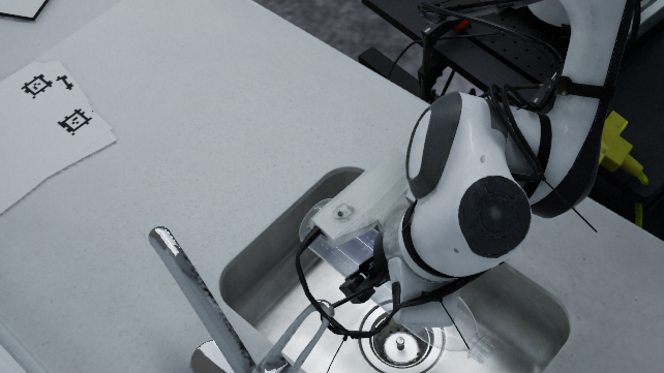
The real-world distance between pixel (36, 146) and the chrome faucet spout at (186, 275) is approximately 42.9 cm.
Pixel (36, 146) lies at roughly 110.5 cm from the camera.
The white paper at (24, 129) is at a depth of 112.6 cm.
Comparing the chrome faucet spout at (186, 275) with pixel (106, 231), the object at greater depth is pixel (106, 231).
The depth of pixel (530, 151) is 70.5 cm.
